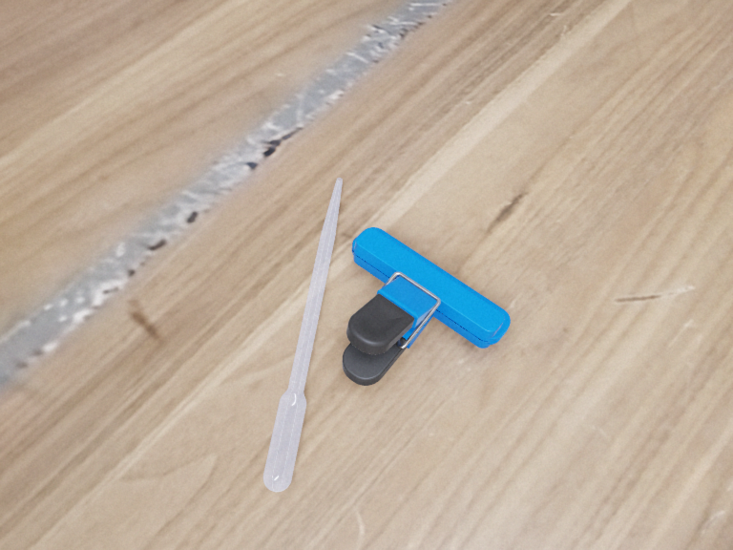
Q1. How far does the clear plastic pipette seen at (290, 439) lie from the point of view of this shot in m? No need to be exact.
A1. 0.29

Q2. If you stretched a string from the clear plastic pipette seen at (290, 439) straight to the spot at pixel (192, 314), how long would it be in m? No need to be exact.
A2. 0.08

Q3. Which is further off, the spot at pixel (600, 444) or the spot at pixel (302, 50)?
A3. spot at pixel (302, 50)

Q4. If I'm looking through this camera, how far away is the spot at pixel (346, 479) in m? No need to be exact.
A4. 0.29

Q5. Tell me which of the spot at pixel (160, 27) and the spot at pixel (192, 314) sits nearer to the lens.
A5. spot at pixel (192, 314)

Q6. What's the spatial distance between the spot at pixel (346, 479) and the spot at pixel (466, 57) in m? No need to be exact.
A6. 0.24

